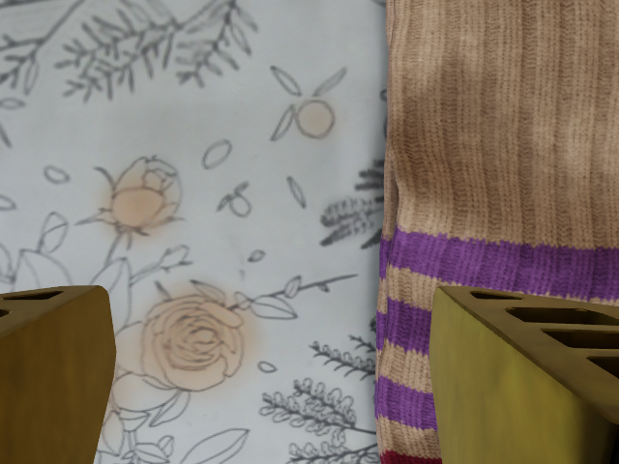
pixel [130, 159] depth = 173 millimetres
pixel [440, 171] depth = 162 millimetres
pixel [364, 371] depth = 185 millimetres
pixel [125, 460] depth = 188 millimetres
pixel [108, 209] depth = 175 millimetres
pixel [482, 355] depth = 74 millimetres
